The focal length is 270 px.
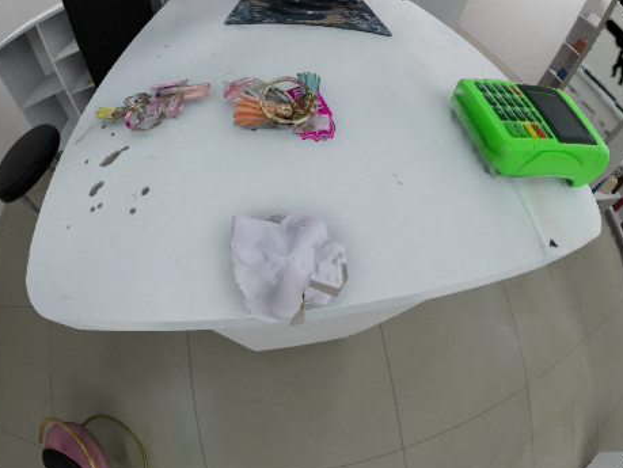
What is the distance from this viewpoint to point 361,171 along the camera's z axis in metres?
0.13

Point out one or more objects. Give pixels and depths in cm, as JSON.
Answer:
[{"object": "key chain", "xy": [270, 110], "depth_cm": 13.1}, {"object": "green card terminal", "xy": [527, 122], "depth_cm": 13.0}]

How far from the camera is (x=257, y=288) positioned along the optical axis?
86 mm

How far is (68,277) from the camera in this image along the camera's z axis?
9.0cm

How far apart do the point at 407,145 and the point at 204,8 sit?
34.0 cm

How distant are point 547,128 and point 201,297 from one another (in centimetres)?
23.0

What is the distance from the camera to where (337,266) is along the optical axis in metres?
0.09

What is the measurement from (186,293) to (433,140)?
0.16 m

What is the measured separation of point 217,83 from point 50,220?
140 mm

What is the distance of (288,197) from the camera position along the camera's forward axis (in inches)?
4.80

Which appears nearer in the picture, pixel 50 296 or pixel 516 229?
pixel 50 296

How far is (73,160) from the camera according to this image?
121 mm

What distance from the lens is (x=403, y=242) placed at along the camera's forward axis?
0.385 ft

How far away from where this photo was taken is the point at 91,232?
10.2 cm

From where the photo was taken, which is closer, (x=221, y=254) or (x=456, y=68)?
(x=221, y=254)

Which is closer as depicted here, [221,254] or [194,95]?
[221,254]

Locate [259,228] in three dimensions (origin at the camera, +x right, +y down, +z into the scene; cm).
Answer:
(-1.8, -0.2, 9.6)

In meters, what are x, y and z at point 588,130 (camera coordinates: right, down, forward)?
(0.217, -0.081, 0.121)
